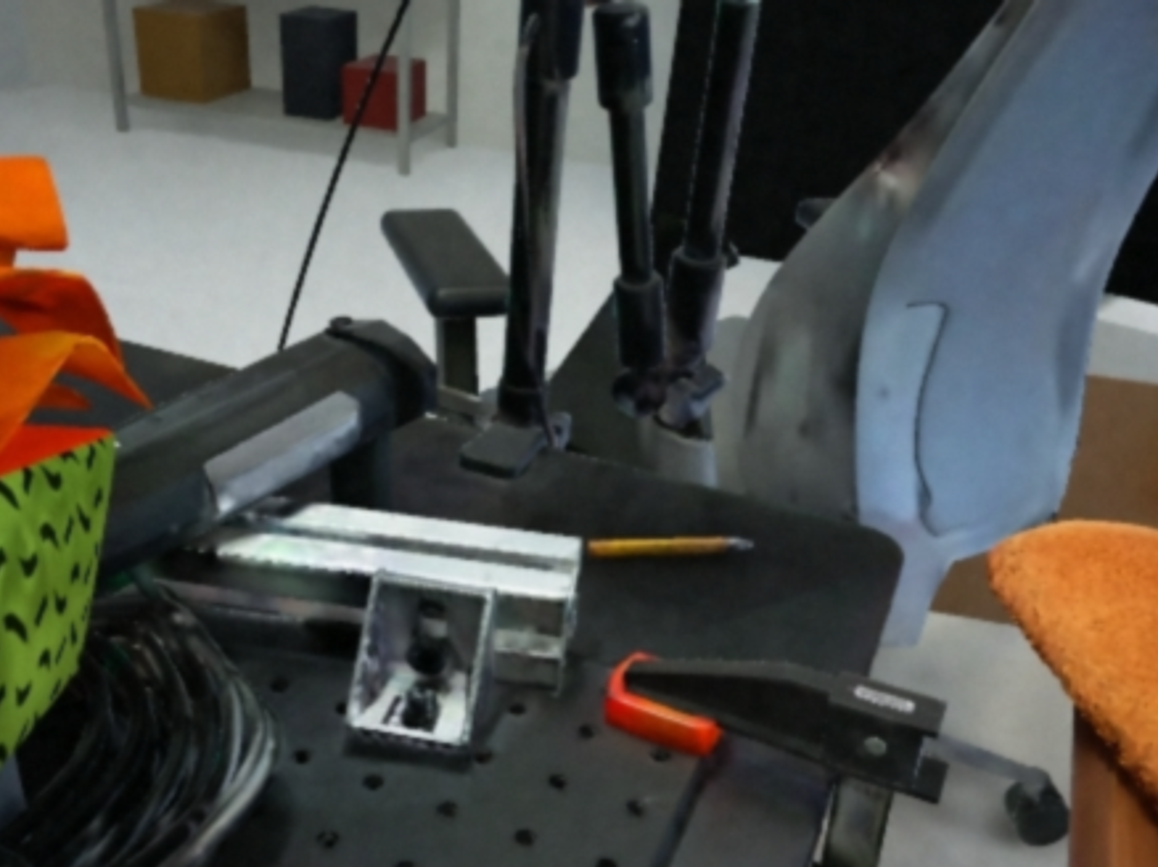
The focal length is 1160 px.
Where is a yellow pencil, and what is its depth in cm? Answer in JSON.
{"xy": [643, 551], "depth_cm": 48.8}
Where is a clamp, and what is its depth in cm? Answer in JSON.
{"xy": [879, 765], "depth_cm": 35.0}
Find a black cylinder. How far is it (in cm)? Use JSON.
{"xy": [175, 466], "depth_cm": 37.6}
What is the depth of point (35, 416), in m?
0.569
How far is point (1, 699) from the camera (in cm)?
24.9
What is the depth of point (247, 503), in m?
0.395
